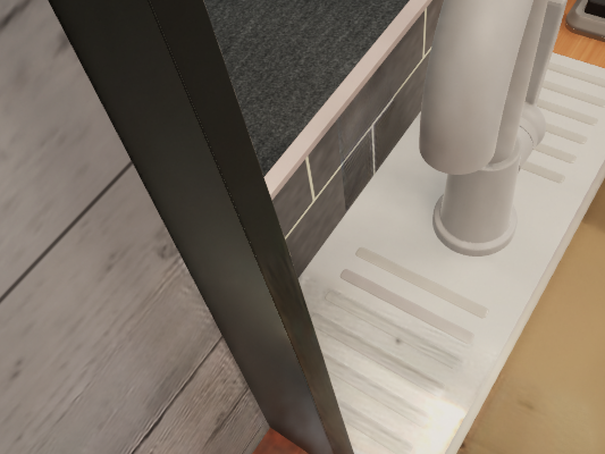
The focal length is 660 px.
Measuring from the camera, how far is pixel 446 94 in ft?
0.685

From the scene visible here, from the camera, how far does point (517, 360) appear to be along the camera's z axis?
0.458 m

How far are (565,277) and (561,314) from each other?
3.1 cm

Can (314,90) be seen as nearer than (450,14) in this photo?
No

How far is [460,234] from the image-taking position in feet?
1.277

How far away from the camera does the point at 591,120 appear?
44.0 centimetres

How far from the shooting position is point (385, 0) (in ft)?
4.369

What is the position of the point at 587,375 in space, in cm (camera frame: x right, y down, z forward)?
(19.0, 9.9, 44.8)

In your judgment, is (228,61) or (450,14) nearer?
(450,14)

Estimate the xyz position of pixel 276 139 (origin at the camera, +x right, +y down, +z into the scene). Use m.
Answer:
(-0.046, -0.155, 1.163)

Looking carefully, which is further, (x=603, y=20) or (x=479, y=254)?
(x=603, y=20)

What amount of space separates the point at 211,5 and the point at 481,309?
3.856 ft

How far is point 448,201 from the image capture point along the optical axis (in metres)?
0.379

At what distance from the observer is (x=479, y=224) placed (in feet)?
1.232

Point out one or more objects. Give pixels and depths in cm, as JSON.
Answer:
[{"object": "tap spout", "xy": [488, 32], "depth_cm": 19.9}]

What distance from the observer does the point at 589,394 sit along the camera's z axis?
0.440 metres

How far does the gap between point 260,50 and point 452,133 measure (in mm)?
1131

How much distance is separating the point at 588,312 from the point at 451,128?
12.31 inches
